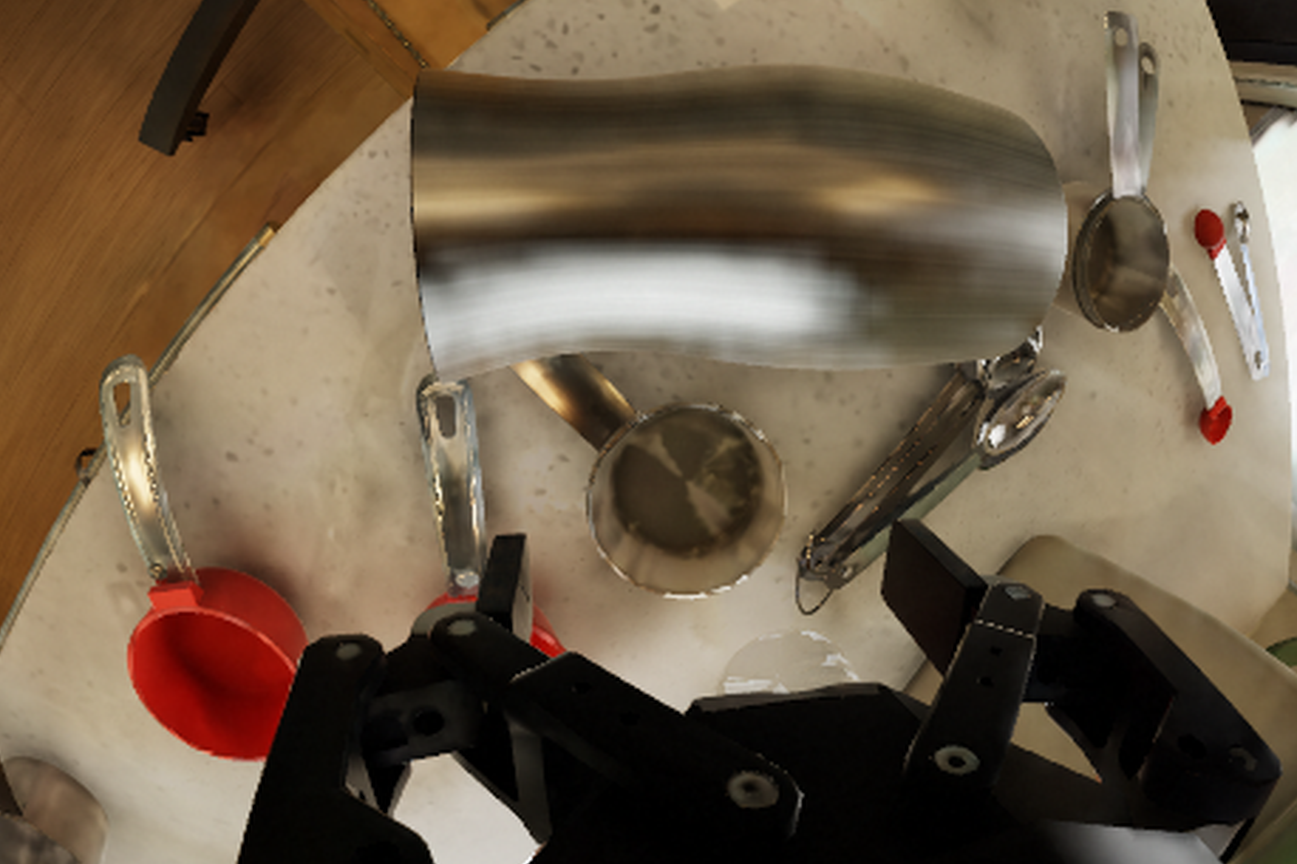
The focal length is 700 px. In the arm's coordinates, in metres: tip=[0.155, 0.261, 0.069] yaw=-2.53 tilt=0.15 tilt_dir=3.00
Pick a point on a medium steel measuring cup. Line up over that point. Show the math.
Medium steel measuring cup: at (706, 499)
Where the gripper would land: (643, 428)
Gap right in the image ≈ 0.021 m
Gap up in the image ≈ -0.024 m
Image right, in the arm's axes = (cos(yaw), sin(yaw)) = (cos(-2.53), sin(-2.53)) = (-0.819, -0.574)
Image up, in the arm's axes = (-sin(yaw), cos(yaw)) = (0.574, -0.819)
Move = gap right * image right + gap up * image up = 0.021 * (-0.819, -0.574) + (-0.024) * (0.574, -0.819) = (-0.031, 0.008) m
Target = tip + move = (0.155, 0.261) + (-0.031, 0.008) = (0.124, 0.269) m
Length of the move = sqrt((-0.031)^2 + 0.008^2) = 0.032 m
Lined up already (within 0.02 m)? 0.032 >= 0.02, so no
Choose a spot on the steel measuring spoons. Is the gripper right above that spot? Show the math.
Steel measuring spoons: at (853, 533)
Where the gripper would land: (643, 428)
Gap right in the image ≈ 0.084 m
Gap up in the image ≈ -0.047 m
Image right, in the arm's axes = (cos(yaw), sin(yaw)) = (cos(-2.53), sin(-2.53)) = (-0.819, -0.574)
Image up, in the arm's axes = (-sin(yaw), cos(yaw)) = (0.574, -0.819)
Move = gap right * image right + gap up * image up = 0.084 * (-0.819, -0.574) + (-0.047) * (0.574, -0.819) = (-0.096, -0.010) m
Target = tip + move = (0.155, 0.261) + (-0.096, -0.010) = (0.059, 0.251) m
Length of the move = sqrt((-0.096)^2 + (-0.010)^2) = 0.097 m
Lined up (within 0.02 m)? 0.097 >= 0.02, so no
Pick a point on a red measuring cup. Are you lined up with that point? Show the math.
Red measuring cup: at (227, 684)
Where the gripper would land: (643, 428)
Gap right in the image ≈ -0.175 m
Gap up in the image ≈ -0.097 m
Image right, in the arm's axes = (cos(yaw), sin(yaw)) = (cos(-2.53), sin(-2.53)) = (-0.819, -0.574)
Image up, in the arm's axes = (-sin(yaw), cos(yaw)) = (0.574, -0.819)
Move = gap right * image right + gap up * image up = -0.175 * (-0.819, -0.574) + (-0.097) * (0.574, -0.819) = (0.088, 0.180) m
Target = tip + move = (0.155, 0.261) + (0.088, 0.180) = (0.243, 0.441) m
Length of the move = sqrt(0.088^2 + 0.180^2) = 0.200 m
Lined up (within 0.02 m)? 0.200 >= 0.02, so no
